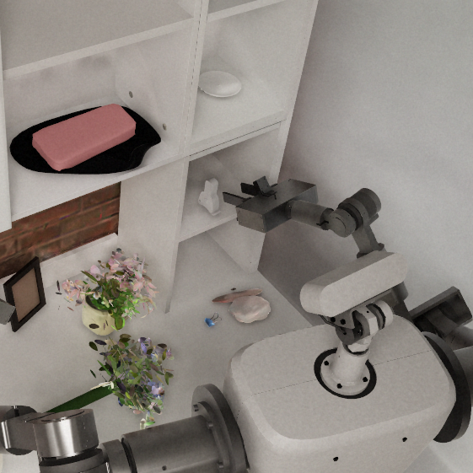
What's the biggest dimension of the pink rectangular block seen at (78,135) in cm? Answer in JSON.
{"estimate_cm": 21}
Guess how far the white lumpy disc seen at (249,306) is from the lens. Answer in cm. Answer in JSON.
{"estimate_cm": 220}
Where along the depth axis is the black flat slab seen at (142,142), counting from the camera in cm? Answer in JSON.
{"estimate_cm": 180}
